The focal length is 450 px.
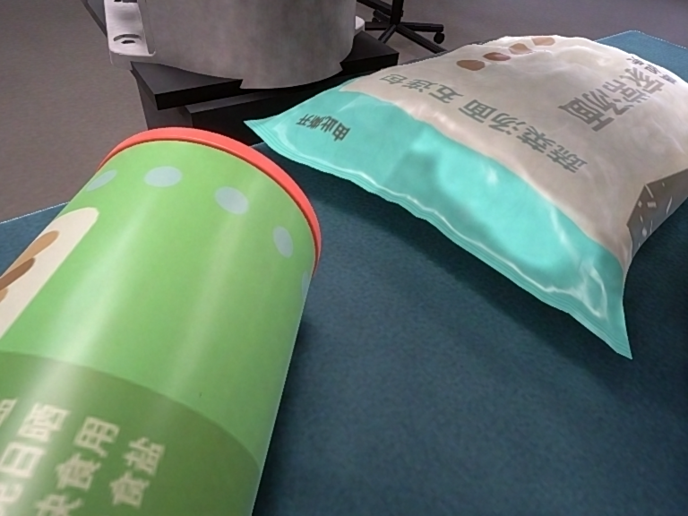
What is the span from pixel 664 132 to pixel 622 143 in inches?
1.32

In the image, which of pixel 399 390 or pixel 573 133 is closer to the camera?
pixel 399 390

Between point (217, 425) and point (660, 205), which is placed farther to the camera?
point (660, 205)

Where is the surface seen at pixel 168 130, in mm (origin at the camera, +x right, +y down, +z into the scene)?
(-43, -32, 113)

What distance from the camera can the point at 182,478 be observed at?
6.7 cm

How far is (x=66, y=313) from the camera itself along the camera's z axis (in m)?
0.072

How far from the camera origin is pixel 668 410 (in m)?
0.144

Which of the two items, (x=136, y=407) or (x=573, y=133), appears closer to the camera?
(x=136, y=407)

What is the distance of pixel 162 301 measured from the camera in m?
0.079

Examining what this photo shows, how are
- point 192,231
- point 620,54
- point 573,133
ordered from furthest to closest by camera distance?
point 620,54, point 573,133, point 192,231

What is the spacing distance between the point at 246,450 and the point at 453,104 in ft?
0.519

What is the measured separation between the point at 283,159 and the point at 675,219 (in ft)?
0.631

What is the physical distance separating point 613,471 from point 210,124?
0.817 ft

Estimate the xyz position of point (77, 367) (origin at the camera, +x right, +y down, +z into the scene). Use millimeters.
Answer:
(-39, 16, 67)

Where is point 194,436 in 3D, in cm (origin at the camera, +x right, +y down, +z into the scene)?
(-2.3, 2.8, 7.1)

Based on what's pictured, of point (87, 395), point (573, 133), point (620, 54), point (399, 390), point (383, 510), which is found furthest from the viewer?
point (620, 54)

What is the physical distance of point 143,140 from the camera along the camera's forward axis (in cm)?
11.2

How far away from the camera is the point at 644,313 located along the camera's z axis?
173 millimetres

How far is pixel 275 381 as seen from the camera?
0.095 m

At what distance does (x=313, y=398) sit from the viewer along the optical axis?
0.449ft

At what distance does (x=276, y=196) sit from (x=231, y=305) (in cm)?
3.6

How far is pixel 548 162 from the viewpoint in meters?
0.170

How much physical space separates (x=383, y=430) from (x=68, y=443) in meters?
0.090
